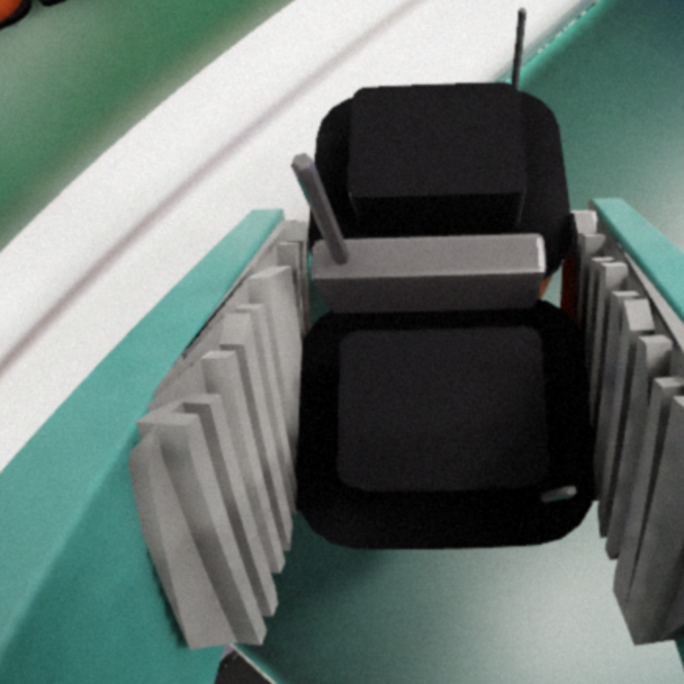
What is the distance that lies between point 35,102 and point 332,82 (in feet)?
0.257

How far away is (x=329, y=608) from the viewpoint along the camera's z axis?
0.116 meters

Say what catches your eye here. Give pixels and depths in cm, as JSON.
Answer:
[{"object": "black twin assembly", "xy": [464, 365], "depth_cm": 5.5}]

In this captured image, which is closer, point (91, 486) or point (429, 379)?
point (91, 486)

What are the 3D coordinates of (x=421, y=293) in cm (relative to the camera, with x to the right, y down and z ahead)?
(0.8, -0.5, 6.1)

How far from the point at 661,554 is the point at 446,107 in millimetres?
48

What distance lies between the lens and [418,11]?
135mm

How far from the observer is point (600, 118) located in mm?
131

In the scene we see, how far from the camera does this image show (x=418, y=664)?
0.113 meters

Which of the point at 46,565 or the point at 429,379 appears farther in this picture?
the point at 429,379

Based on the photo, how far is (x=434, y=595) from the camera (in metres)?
0.115

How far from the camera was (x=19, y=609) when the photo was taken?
0.98 inches

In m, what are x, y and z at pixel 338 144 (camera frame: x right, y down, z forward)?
(-0.001, -0.023, 0.073)

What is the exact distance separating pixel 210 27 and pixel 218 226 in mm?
58

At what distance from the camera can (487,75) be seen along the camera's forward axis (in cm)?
12.9

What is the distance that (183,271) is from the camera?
12.4 cm
